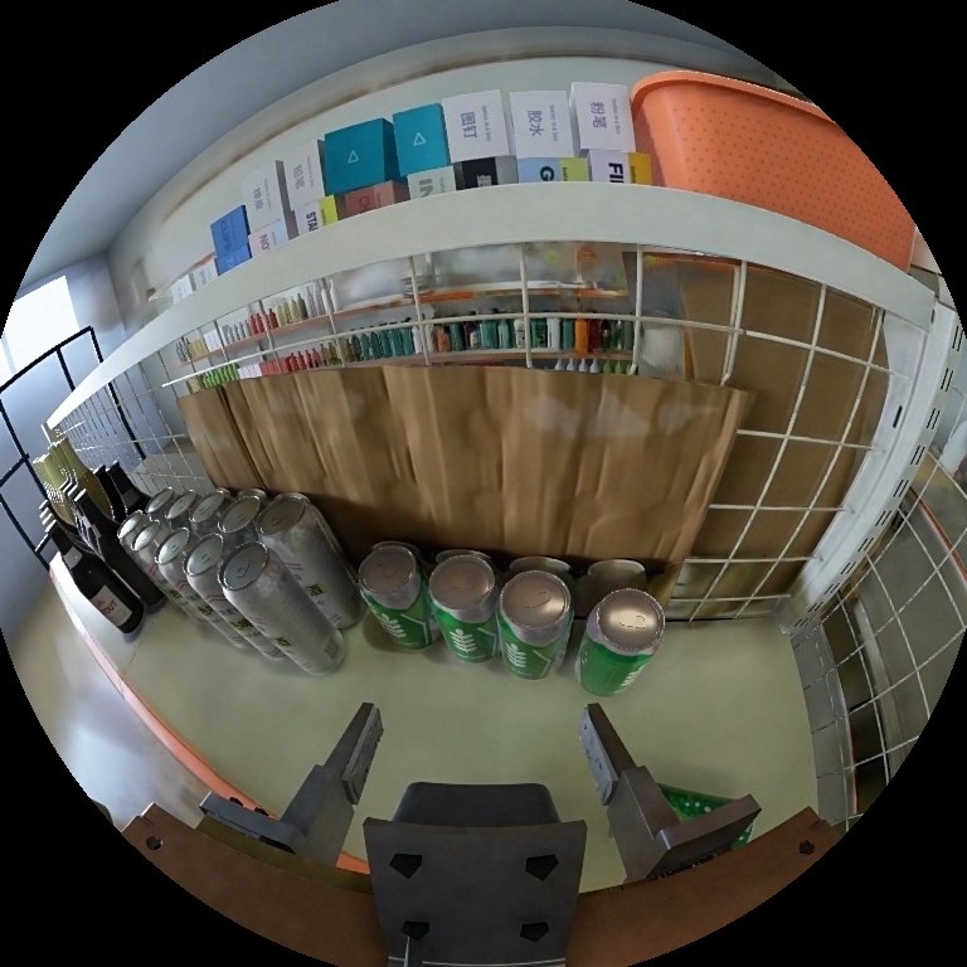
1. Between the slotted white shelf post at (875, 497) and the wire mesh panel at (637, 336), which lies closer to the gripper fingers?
wire mesh panel
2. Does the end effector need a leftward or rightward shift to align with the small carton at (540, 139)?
right
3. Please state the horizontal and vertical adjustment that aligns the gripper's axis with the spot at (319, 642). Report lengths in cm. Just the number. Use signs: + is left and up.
(16.1, -7.8)
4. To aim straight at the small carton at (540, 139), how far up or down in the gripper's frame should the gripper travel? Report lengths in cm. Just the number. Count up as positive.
31.1
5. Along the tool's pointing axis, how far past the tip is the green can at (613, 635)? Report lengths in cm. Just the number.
11.3
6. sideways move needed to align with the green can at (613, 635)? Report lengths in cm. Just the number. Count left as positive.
-9.5
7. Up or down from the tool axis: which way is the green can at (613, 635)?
down
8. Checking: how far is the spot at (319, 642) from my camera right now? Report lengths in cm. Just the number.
29.2
